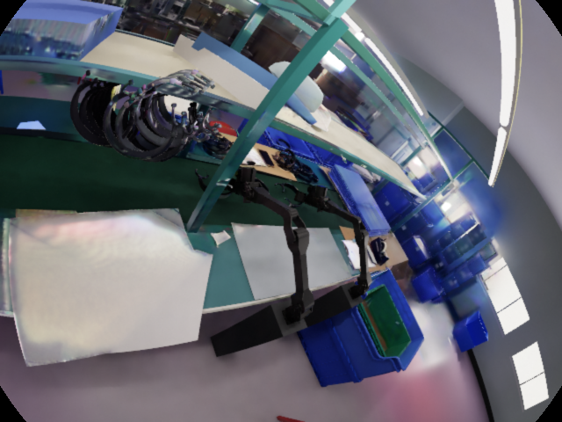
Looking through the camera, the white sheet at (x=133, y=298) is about 55 cm away.
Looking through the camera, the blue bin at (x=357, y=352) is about 126 cm away.
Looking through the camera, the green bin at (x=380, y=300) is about 164 cm away.
